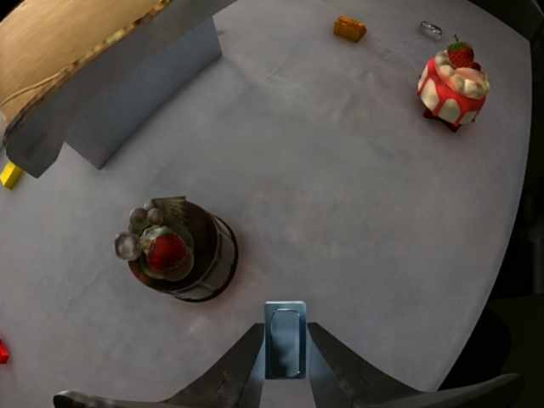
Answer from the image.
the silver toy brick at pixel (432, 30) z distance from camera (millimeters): 263
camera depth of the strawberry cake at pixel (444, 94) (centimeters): 18.1
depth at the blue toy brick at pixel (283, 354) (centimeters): 8.9
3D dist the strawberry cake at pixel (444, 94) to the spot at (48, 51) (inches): 10.3
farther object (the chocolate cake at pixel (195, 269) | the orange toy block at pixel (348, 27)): orange toy block
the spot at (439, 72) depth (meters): 0.177
